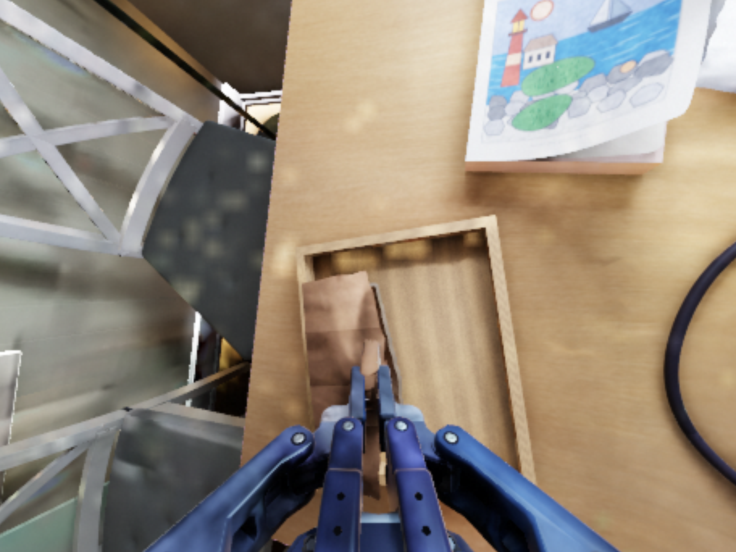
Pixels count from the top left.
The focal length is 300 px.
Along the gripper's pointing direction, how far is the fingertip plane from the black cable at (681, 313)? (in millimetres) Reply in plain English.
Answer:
Along the tool axis, the black cable at (681, 313) sits beyond the tool tip by 46mm.
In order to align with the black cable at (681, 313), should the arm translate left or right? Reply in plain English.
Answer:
To center on the black cable at (681, 313), the arm must translate right.
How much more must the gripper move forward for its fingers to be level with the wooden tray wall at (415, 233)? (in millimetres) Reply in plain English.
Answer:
Depth-wise, along the approach, the wooden tray wall at (415, 233) lies in front of the fingers by 101mm.
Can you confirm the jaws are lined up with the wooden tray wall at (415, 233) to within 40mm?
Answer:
No.
